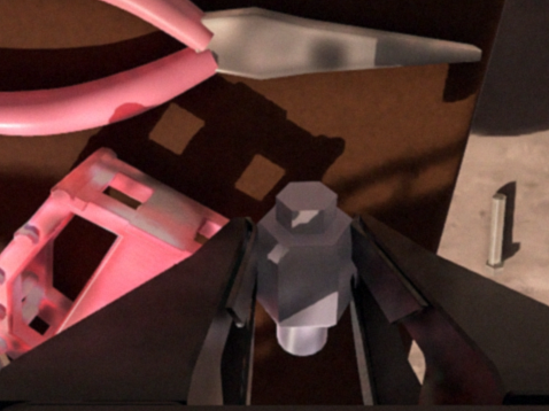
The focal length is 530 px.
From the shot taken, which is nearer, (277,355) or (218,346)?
(218,346)

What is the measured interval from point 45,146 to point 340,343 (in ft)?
0.430

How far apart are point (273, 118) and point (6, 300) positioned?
0.100 metres

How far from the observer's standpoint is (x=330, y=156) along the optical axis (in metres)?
0.169

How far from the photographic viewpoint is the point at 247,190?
175 mm

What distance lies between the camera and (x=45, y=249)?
0.177 metres

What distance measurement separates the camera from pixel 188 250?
0.156 metres

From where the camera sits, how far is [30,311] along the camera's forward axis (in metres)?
0.186

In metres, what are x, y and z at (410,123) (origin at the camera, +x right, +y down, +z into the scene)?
(0.042, -0.026, 0.163)

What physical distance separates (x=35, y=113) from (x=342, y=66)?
0.087 metres

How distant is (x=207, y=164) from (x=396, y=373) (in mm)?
90

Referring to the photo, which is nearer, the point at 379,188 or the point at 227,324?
the point at 227,324

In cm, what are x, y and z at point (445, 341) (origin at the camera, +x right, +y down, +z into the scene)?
(2.2, 1.8, 6.9)

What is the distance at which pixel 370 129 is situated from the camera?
164 mm

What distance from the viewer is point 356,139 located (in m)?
0.166

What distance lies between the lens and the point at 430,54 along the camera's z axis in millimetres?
143

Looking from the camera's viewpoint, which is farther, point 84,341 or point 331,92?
point 331,92
